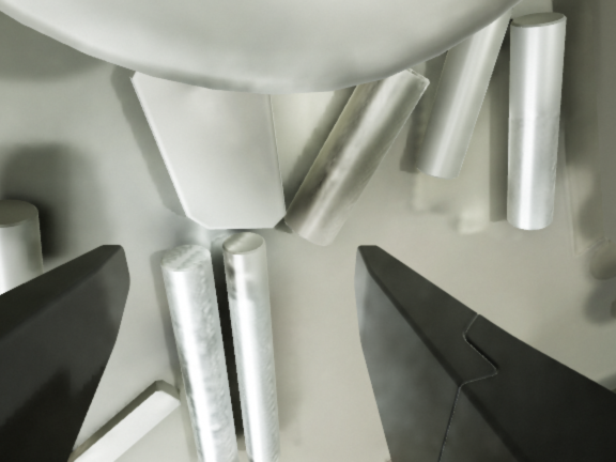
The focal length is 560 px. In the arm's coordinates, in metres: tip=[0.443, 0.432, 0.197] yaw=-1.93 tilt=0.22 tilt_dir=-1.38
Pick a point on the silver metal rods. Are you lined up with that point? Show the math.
Silver metal rods: at (200, 367)
Where the gripper would land: (198, 67)
Gap right in the picture ~ -0.014 m
Gap up in the picture ~ -0.190 m
Picture right, in the arm's axes = (cos(yaw), sin(yaw)) = (cos(-1.93), sin(-1.93)) = (-0.352, -0.936)
Picture up, in the arm's axes = (-sin(yaw), cos(yaw)) = (0.936, -0.352)
Move = gap right * picture right + gap up * picture up = -0.014 * (-0.352, -0.936) + (-0.190) * (0.936, -0.352) = (-0.173, 0.080) m
New position = tip + move = (0.443, 0.432) + (-0.173, 0.080) = (0.270, 0.512) m
Length of the move = sqrt((-0.173)**2 + 0.080**2) = 0.191 m
Lined up (within 0.02 m)? 0.191 >= 0.02, so no
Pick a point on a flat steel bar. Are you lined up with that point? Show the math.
Flat steel bar: at (113, 437)
Where the gripper would land: (198, 67)
Gap right in the picture ~ -0.081 m
Gap up in the picture ~ -0.263 m
Picture right, in the arm's axes = (cos(yaw), sin(yaw)) = (cos(-1.93), sin(-1.93)) = (-0.352, -0.936)
Picture up, in the arm's axes = (-sin(yaw), cos(yaw)) = (0.936, -0.352)
Move = gap right * picture right + gap up * picture up = -0.081 * (-0.352, -0.936) + (-0.263) * (0.936, -0.352) = (-0.218, 0.168) m
New position = tip + move = (0.443, 0.432) + (-0.218, 0.168) = (0.225, 0.600) m
Length of the move = sqrt((-0.218)**2 + 0.168**2) = 0.275 m
Lined up (within 0.02 m)? 0.275 >= 0.02, so no
